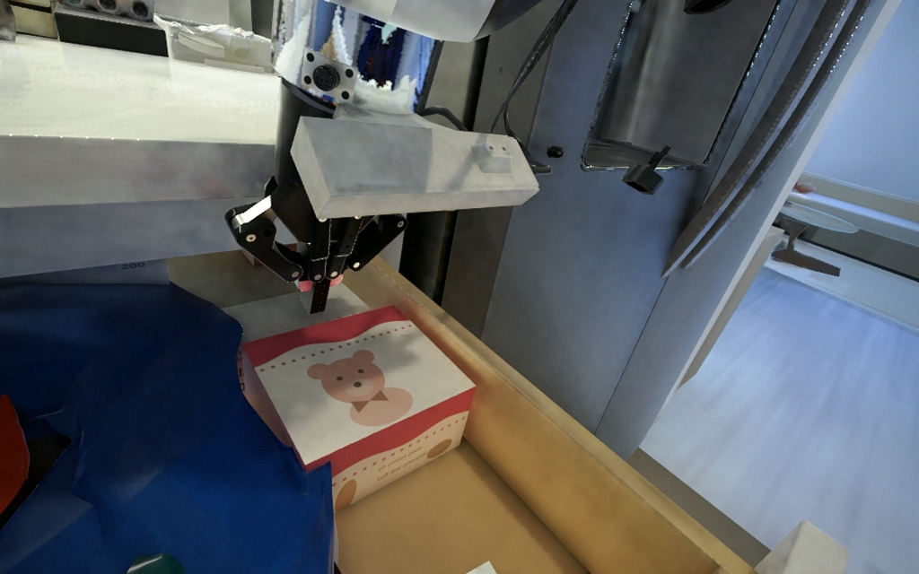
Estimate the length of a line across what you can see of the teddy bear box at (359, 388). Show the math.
True span ≈ 13.2 cm
Edges: (323, 322), (406, 474)
Apparent span = √((406 - 323)² + (474 - 322)²) = 173 px
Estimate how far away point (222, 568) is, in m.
0.179
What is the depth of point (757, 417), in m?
1.675
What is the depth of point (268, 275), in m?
0.431
